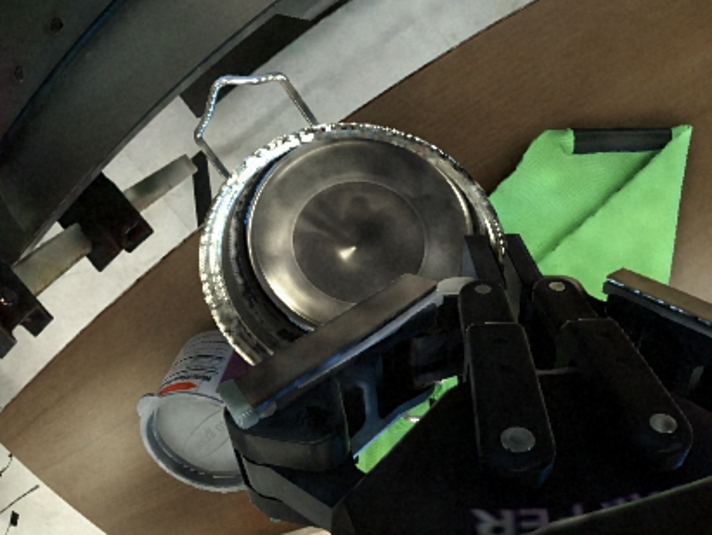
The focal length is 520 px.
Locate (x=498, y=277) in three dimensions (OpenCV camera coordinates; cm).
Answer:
(3.8, 0.3, 13.6)

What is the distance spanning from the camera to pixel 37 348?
1.19 meters

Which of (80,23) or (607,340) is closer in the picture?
(607,340)

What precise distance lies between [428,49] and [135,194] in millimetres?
682

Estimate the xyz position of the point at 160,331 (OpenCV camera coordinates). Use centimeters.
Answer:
(-10.9, 3.4, 27.1)

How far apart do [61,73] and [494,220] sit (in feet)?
0.56

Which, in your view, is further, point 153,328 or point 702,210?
point 153,328

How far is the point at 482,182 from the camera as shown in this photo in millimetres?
225

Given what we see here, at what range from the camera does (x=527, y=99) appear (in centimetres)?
20.8

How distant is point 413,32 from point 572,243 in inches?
28.67

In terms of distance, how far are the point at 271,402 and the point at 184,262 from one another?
181mm

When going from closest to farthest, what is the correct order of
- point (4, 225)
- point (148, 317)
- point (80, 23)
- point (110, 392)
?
1. point (80, 23)
2. point (4, 225)
3. point (148, 317)
4. point (110, 392)

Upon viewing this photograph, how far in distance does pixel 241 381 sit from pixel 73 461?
32.7 centimetres

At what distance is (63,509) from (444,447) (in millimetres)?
1954

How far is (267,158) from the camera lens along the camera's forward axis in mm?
151

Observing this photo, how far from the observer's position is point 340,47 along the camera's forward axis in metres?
0.85

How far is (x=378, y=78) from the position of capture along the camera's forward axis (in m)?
0.87

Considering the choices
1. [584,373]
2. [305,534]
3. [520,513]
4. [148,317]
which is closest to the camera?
[520,513]

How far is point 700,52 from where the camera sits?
18.8 centimetres

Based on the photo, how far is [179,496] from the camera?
331 millimetres

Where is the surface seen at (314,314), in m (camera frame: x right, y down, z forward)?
(-0.016, 0.018, 0.203)

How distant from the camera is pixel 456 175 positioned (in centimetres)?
14.8

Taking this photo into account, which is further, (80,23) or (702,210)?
(702,210)
